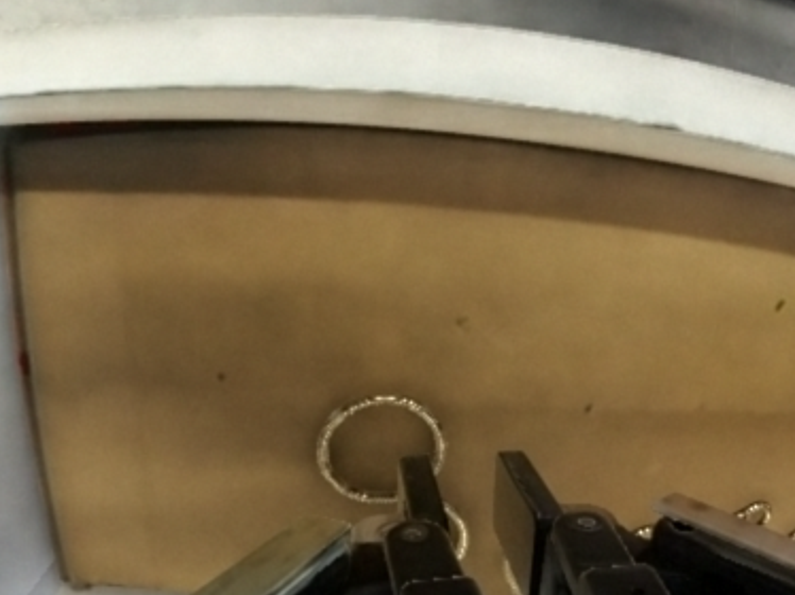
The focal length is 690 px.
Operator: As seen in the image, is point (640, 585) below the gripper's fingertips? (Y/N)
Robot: Y.
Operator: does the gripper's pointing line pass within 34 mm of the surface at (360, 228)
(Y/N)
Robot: N
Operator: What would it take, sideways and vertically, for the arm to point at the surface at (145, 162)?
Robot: Needs 80 mm to the left and 79 mm up to point at the surface at (145, 162).
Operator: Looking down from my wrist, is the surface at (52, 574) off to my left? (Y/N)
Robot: Y
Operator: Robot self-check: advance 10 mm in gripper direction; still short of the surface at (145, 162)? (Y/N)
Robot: Y
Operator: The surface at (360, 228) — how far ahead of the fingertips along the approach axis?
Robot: Roughly 22 mm.
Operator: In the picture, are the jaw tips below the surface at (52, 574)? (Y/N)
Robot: N.
